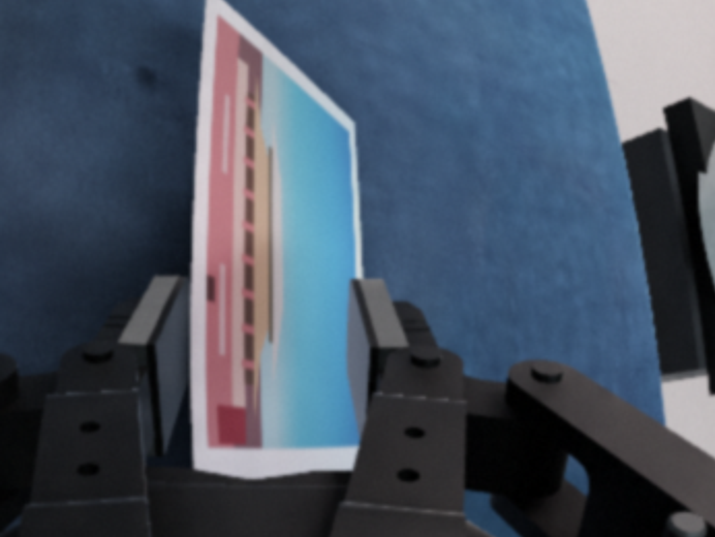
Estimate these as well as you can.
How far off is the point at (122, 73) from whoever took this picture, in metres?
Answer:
Looks like 0.206m.
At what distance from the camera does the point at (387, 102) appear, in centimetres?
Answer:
26.9cm, roughly.
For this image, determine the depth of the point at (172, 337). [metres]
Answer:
Roughly 0.135m.
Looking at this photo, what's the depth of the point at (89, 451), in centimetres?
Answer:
7.8cm.
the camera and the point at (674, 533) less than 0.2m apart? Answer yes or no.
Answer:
yes
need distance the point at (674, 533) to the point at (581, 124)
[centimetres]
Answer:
Best guess: 29.9cm.
